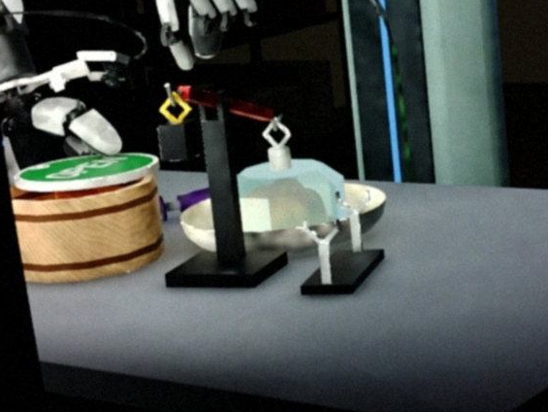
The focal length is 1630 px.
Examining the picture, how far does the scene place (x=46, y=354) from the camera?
1253 millimetres

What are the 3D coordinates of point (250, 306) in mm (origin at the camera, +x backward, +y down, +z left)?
(-1323, 82, 19)

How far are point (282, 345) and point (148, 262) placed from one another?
12.44 inches

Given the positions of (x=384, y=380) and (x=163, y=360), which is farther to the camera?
(x=163, y=360)

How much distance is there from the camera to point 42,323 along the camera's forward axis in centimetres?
134.1

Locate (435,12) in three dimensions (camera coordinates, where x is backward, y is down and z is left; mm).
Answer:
(-1916, -228, -190)

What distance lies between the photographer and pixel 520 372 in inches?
43.07

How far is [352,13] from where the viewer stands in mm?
1970

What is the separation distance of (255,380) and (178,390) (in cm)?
5.7

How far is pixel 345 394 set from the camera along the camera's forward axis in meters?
1.089

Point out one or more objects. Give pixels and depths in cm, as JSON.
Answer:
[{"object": "sign", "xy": [129, 169], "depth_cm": 151.4}, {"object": "weight", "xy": [179, 143], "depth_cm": 132.8}, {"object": "rack", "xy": [348, 266], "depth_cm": 137.9}, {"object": "black upright stand", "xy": [240, 274], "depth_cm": 137.7}]

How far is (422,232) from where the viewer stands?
4.934 ft

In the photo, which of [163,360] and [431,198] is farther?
[431,198]

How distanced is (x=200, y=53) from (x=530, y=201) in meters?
0.350

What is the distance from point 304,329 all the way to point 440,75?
75.3 centimetres

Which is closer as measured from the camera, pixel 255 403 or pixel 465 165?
pixel 255 403

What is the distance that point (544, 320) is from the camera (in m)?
1.202

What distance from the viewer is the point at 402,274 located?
1.369 meters
